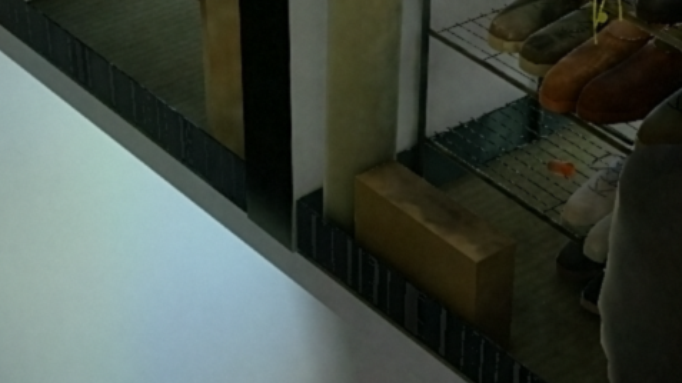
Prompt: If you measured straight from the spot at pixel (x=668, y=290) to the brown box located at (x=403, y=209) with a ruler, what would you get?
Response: 0.49 meters

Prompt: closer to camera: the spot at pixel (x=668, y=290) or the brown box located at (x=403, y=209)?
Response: the spot at pixel (x=668, y=290)

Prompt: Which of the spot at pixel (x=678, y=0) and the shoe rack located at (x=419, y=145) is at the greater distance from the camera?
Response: the shoe rack located at (x=419, y=145)

